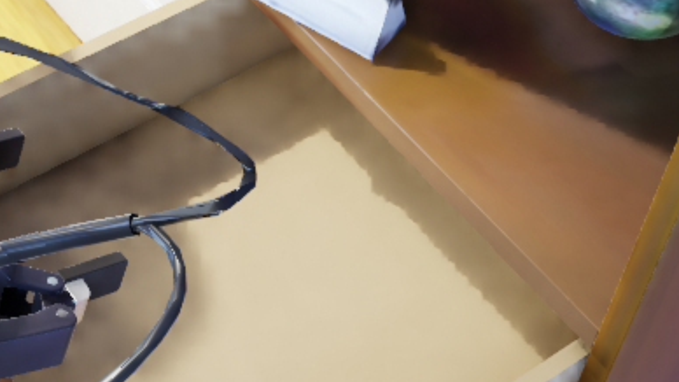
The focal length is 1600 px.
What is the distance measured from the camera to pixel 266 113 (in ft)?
3.424

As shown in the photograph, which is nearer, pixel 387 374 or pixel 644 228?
pixel 644 228

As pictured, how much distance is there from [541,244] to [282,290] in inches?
7.03

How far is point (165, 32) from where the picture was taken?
976mm

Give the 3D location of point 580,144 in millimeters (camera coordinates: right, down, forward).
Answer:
(135, -26, 901)

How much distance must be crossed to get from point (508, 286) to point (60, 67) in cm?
47.9

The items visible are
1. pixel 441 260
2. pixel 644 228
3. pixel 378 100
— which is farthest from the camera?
pixel 441 260

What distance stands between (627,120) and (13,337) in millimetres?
394

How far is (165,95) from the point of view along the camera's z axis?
1023mm

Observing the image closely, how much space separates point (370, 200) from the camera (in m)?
1.008

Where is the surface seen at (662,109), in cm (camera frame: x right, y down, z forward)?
(18.5, -4.6, 92.3)

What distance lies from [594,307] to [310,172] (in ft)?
0.813

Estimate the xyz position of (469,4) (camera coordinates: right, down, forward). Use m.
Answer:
(0.078, -0.111, 0.960)

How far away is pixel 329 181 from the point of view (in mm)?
1015

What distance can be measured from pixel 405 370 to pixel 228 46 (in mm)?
246

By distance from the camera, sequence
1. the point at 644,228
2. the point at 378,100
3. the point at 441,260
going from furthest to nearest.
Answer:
the point at 441,260 > the point at 378,100 > the point at 644,228

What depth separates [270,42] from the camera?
106.0 cm

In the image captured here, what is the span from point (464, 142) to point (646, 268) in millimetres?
163

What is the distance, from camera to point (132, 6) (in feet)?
7.104

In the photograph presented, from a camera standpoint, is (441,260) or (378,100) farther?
(441,260)

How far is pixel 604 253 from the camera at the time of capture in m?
0.856

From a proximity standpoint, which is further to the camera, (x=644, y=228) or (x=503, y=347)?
(x=503, y=347)

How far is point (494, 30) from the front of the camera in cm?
94.9
